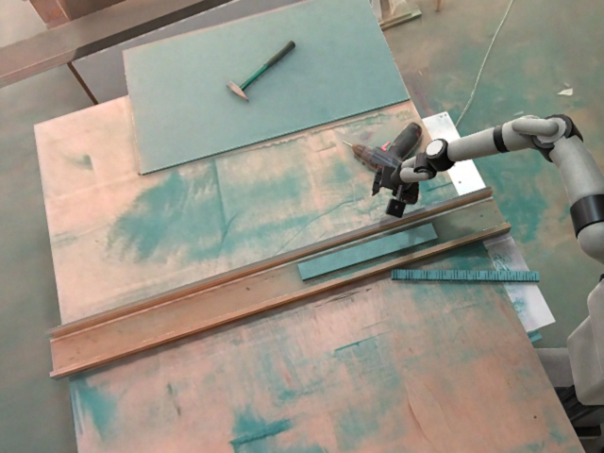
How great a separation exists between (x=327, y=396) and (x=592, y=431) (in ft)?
3.163

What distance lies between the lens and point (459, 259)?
1752 millimetres

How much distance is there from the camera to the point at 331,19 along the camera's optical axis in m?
2.170

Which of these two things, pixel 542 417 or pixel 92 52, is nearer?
pixel 542 417

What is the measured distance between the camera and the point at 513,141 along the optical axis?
1.379 meters

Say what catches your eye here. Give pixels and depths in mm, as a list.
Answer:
- hammer [271, 61]: 2097 mm
- narrow teal grooved strip [444, 276]: 1717 mm
- cordless drill [403, 146]: 1880 mm
- large plain sheet [197, 120]: 2051 mm
- plain green board [375, 247]: 1762 mm
- long brown wooden rail [77, 354]: 1749 mm

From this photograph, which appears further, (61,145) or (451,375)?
(61,145)

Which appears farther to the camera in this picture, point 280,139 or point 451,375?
point 280,139

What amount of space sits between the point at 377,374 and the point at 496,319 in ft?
1.160

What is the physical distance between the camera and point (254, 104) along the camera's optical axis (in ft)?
6.730

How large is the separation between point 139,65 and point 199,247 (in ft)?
2.468

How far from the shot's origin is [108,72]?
2.861m

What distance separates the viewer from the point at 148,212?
6.360 feet

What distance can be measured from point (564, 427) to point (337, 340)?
60.2cm

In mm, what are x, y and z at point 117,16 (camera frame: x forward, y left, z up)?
(2756, 816, 929)

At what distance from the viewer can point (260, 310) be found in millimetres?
1721

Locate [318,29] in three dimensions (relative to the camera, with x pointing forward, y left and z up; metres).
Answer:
(2.157, -0.057, 0.681)

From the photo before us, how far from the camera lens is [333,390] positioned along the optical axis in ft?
5.370
